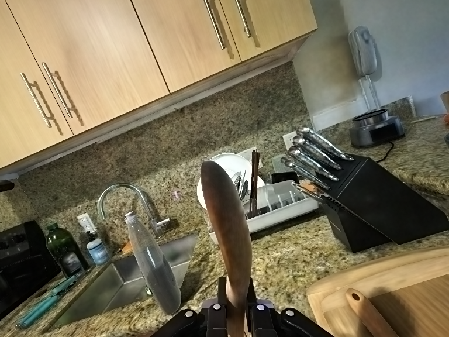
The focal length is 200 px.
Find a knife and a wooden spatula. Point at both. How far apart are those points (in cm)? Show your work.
Knife: pixel (329, 161), depth ≈ 46.8 cm
Wooden spatula: pixel (356, 300), depth ≈ 32.1 cm
Gap in the image plane ≈ 23.3 cm
Depth gap = 46.8 − 32.1 = 14.7 cm
Straight-line distance = √(gap in the image plane² + depth gap²) = √(23.3² + 14.7²) = 27.5 cm
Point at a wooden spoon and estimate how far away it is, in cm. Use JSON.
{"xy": [220, 217], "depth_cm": 11.3}
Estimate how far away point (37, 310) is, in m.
0.75
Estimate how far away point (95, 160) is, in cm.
107.8
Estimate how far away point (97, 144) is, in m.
1.06
